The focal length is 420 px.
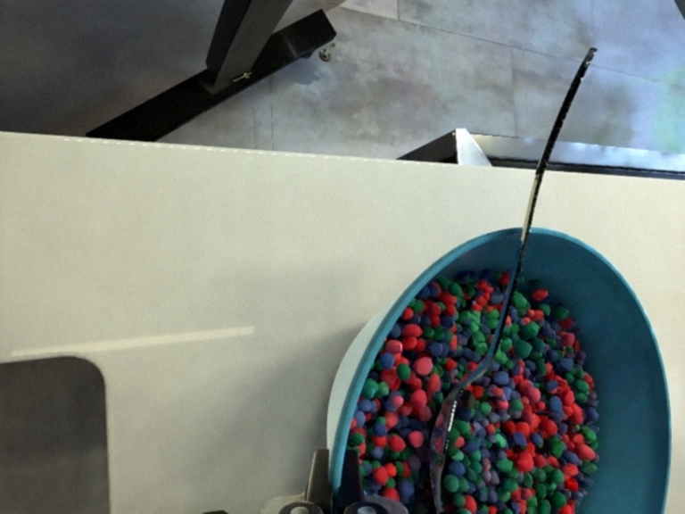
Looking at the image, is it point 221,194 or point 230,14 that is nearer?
point 221,194

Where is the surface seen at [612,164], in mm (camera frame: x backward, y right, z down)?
(-399, 257, -88)

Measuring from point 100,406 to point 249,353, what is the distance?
19.3 cm

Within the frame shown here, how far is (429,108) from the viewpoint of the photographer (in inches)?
51.91

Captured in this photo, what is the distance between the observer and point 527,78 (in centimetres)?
150.4

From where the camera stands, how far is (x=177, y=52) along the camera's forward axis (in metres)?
1.02

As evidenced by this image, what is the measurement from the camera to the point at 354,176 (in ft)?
0.74

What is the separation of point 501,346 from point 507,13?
1.65m

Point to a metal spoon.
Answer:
[450, 410]

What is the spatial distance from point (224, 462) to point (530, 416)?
0.14 meters

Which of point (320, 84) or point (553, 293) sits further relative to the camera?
point (320, 84)

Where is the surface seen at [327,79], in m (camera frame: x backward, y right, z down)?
(-1.178, -0.041, -0.499)

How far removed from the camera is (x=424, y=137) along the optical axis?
1305mm

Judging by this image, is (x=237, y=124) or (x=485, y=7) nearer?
(x=237, y=124)

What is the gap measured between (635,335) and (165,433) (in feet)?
0.72

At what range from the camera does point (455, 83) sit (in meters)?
1.37

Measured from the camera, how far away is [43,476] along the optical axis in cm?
29.8

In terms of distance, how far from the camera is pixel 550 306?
20.9cm
